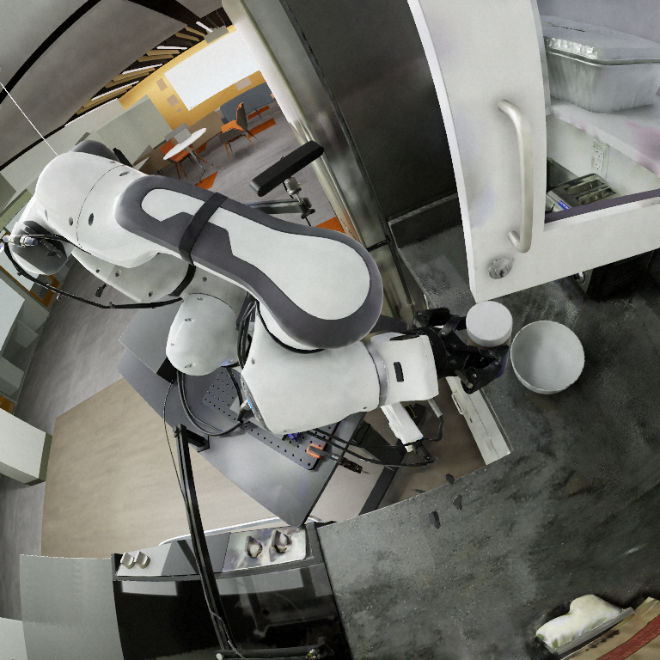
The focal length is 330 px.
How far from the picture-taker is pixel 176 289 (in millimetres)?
550

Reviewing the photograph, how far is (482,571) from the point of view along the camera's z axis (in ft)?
1.53

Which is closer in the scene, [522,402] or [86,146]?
[86,146]

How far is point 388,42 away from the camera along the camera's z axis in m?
0.57

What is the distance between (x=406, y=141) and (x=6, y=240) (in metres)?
0.91

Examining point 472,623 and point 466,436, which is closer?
point 472,623

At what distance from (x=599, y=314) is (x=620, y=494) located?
17.12 inches

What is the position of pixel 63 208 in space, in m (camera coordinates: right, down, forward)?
(-0.280, -0.128, 0.252)

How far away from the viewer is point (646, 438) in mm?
443

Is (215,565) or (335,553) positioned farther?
(215,565)

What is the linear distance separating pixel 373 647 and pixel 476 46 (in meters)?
0.85

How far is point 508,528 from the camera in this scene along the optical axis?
49.5 centimetres

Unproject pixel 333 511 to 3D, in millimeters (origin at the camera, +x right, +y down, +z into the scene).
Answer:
(15, 885, 1446)

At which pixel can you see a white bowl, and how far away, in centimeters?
(554, 365), 62.7 centimeters

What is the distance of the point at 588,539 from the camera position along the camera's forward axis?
406mm

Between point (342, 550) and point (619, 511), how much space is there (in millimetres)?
586

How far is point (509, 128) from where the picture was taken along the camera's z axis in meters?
0.15

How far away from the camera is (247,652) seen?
407 millimetres
